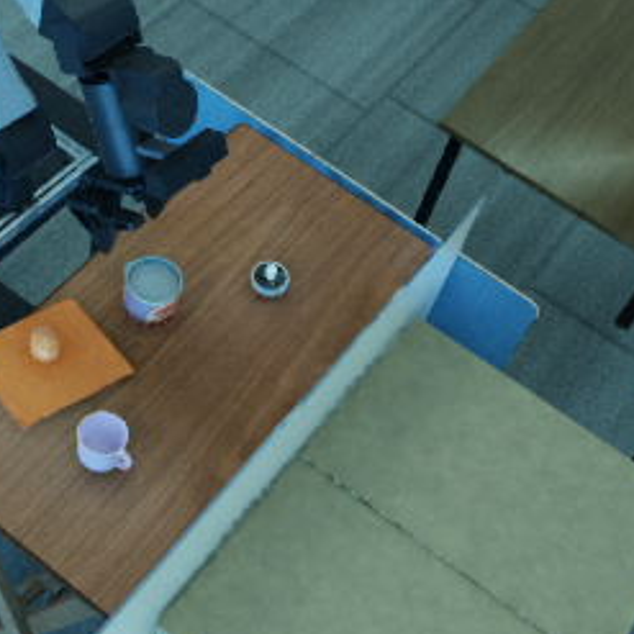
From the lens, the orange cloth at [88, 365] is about 4.3ft away.
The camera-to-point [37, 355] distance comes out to 4.2ft.
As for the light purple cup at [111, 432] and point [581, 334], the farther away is point [581, 334].
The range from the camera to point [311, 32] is 9.1ft.
